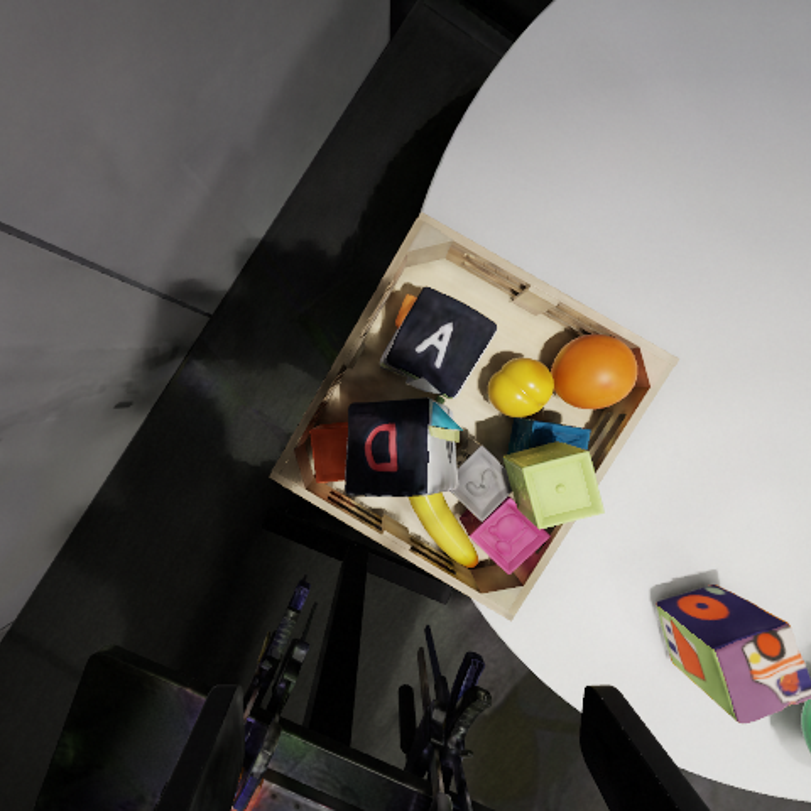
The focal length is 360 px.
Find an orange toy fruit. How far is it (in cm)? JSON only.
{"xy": [580, 382], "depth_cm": 33.9}
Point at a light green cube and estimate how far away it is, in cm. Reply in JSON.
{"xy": [555, 499], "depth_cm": 30.1}
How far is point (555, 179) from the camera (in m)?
0.392
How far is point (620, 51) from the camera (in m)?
0.383
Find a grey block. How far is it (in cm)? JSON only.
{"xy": [480, 472], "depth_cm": 35.5}
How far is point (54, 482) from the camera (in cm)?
97.5
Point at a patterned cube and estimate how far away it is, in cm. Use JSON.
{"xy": [445, 359], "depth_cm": 32.3}
